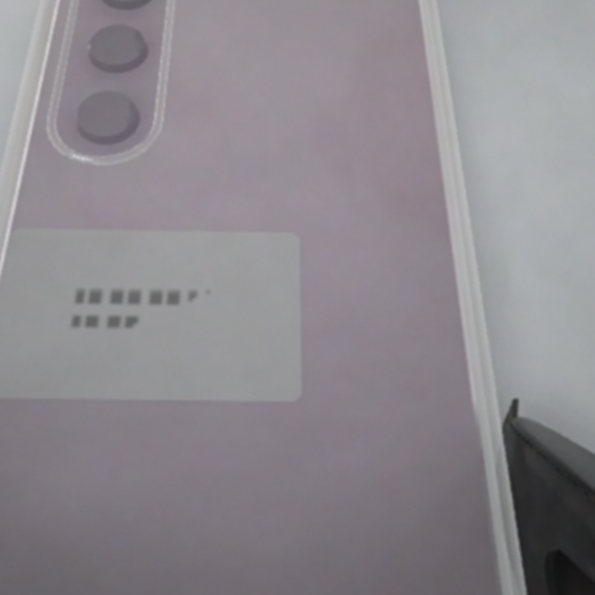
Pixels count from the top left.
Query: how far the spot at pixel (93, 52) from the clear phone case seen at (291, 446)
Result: 7.8 centimetres
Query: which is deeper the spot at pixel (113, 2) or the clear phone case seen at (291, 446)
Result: the spot at pixel (113, 2)
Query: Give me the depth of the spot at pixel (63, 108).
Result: 11.5 centimetres
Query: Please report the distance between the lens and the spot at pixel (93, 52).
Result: 11.9 centimetres
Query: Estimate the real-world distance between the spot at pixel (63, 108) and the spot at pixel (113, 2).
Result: 2.6 centimetres
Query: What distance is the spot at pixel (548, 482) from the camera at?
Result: 8.5 centimetres
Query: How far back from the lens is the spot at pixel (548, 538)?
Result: 8.6 centimetres
